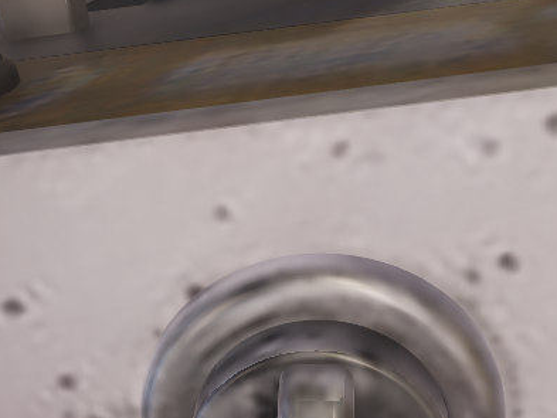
which nearer the spot at (x=296, y=169) vs the spot at (x=122, y=31)	the spot at (x=296, y=169)
Euclidean the spot at (x=142, y=343)–the spot at (x=366, y=354)	3.5 cm
estimated 3D distance, the spot at (x=296, y=169) to the spot at (x=64, y=201)	3.3 cm
the spot at (x=64, y=201) depth from viewpoint	11.2 cm
